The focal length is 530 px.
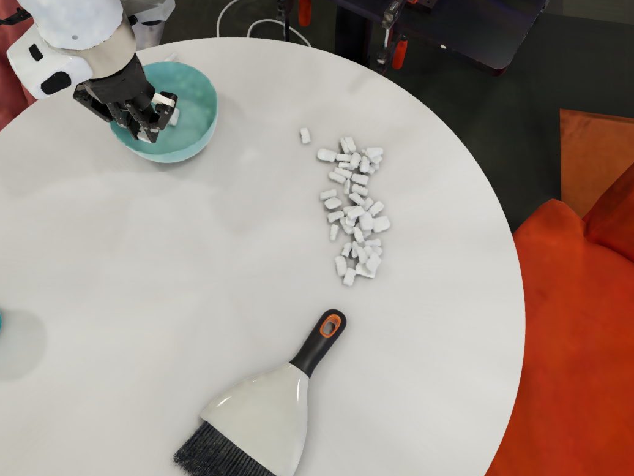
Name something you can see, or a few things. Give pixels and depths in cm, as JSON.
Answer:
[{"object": "white brush", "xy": [248, 451], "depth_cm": 68.0}]

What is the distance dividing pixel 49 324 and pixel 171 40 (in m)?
1.390

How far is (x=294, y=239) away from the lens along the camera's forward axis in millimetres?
817

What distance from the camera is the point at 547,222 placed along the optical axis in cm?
118.7

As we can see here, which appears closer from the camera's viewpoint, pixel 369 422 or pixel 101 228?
pixel 369 422

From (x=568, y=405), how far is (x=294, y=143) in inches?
29.22

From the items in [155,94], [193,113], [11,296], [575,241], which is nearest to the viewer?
[155,94]

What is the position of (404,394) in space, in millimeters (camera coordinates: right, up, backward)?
(123, -219, -736)

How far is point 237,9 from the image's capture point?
1.933 metres

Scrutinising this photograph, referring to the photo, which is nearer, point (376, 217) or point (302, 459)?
point (302, 459)

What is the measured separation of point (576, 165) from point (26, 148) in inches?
62.08

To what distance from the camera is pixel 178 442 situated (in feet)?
2.331

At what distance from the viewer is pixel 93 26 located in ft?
1.711

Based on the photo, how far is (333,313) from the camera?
0.753m

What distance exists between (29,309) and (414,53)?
5.051 feet

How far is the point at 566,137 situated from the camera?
5.765ft

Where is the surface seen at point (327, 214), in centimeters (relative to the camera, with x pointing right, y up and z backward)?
(1.7, 3.7, -83.3)

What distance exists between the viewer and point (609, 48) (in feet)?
6.215
